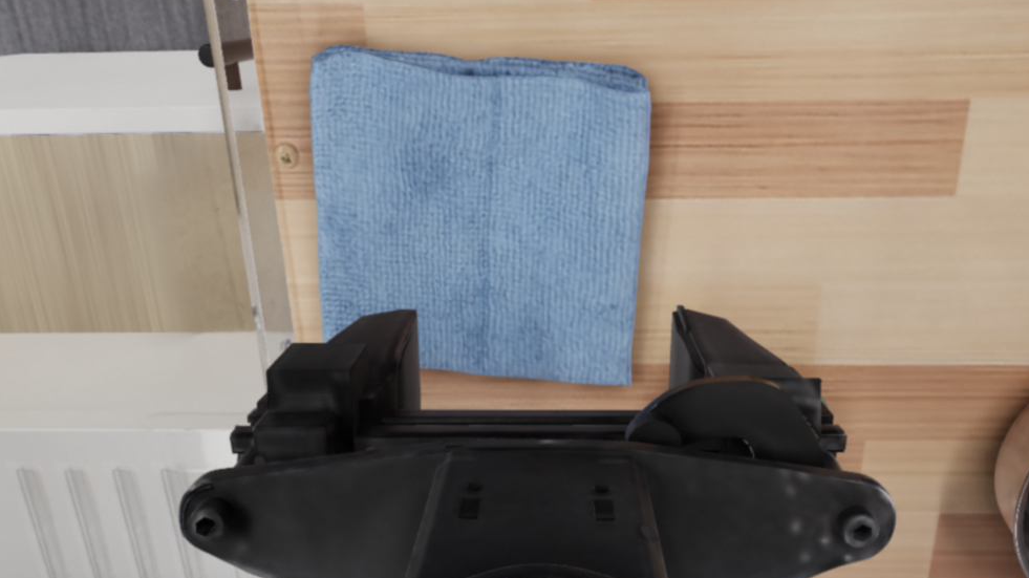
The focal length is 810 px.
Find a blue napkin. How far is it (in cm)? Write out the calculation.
Position in the image: (472, 215)
Edges: (316, 204), (641, 226)
Size in pixels = sqrt((641 - 316)**2 + (226 - 204)**2) = 326 px
Physical size ~ 10.5 cm
Depth = focal length * physical size / size in pixels = 810 * 10.5 / 326 = 26.1 cm
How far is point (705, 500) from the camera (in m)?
0.113
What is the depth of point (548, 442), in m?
0.113
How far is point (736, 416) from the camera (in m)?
0.120
